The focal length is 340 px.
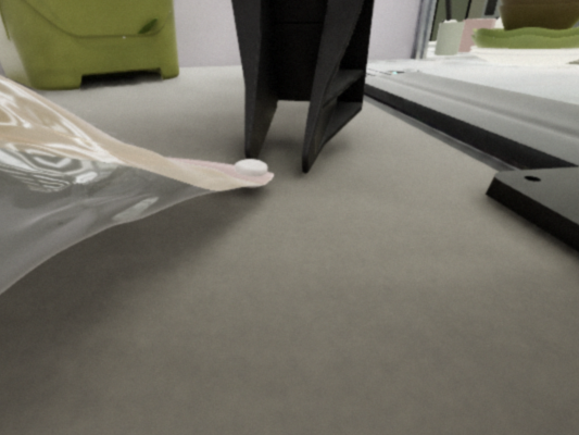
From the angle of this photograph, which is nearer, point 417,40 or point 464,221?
point 464,221

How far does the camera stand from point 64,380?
0.242ft

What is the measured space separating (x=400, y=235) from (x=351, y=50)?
0.423ft

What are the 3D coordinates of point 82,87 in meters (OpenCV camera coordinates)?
(-0.327, -0.204, 0.508)

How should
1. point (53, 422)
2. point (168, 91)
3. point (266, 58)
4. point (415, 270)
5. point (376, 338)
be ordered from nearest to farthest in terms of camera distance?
point (53, 422), point (376, 338), point (415, 270), point (266, 58), point (168, 91)

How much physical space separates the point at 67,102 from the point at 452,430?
1.561 ft

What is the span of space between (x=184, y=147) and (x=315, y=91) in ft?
0.342

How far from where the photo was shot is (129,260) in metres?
0.114

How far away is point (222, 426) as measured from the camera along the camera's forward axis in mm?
66

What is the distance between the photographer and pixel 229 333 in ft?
0.285

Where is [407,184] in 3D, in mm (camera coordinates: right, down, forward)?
(59, -17, 172)

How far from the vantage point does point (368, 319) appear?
9.2 cm

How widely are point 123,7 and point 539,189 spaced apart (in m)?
0.564

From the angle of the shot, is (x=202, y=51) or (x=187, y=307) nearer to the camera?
(x=187, y=307)

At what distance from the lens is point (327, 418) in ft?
0.224

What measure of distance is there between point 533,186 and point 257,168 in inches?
4.60

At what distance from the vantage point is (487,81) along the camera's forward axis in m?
0.524

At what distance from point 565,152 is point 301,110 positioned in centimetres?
20.9

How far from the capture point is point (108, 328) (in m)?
0.087

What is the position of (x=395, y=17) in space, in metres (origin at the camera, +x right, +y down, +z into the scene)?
(0.272, -0.515, 0.879)

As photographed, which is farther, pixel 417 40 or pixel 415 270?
pixel 417 40

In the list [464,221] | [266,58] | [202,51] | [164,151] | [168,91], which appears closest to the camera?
[464,221]

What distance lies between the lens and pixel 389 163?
199 mm
